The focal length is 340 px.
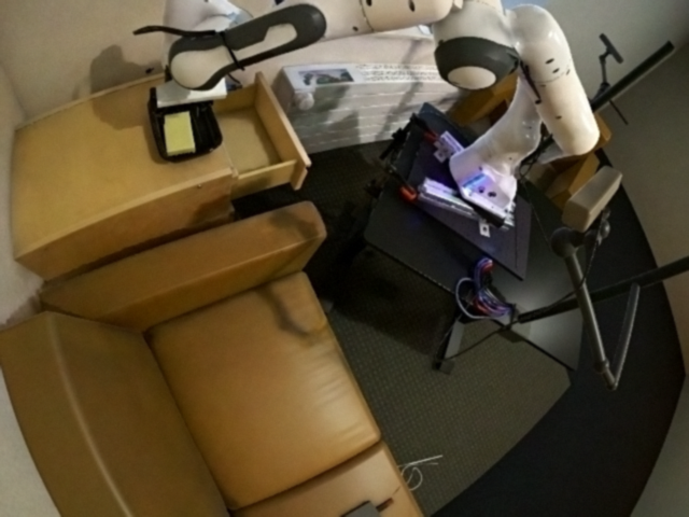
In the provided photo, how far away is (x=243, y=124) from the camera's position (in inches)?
38.67

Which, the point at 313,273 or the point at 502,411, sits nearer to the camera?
the point at 313,273

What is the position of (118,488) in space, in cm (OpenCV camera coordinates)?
(-34.6, 35.3, 34.5)

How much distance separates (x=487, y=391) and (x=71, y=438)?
5.890 ft

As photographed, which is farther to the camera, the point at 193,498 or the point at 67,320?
the point at 193,498

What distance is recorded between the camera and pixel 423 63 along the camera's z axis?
1.340 m

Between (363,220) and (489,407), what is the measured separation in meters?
1.211

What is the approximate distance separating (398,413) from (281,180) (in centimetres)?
112.7

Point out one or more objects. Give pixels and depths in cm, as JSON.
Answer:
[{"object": "pale yellow sponge", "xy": [177, 139], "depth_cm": 66.4}]

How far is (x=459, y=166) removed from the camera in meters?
0.808

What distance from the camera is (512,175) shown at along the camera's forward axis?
77.4 cm

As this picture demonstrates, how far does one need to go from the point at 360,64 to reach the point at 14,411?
1475mm

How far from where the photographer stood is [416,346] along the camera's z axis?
5.081 ft

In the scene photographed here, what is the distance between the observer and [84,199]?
57.0 cm

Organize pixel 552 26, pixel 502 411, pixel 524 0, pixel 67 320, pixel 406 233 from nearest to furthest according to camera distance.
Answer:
pixel 552 26 → pixel 67 320 → pixel 406 233 → pixel 524 0 → pixel 502 411

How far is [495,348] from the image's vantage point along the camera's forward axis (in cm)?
171.5

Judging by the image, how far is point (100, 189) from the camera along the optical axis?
591 mm

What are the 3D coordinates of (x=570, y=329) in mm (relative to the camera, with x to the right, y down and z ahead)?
(761, 238, 937)
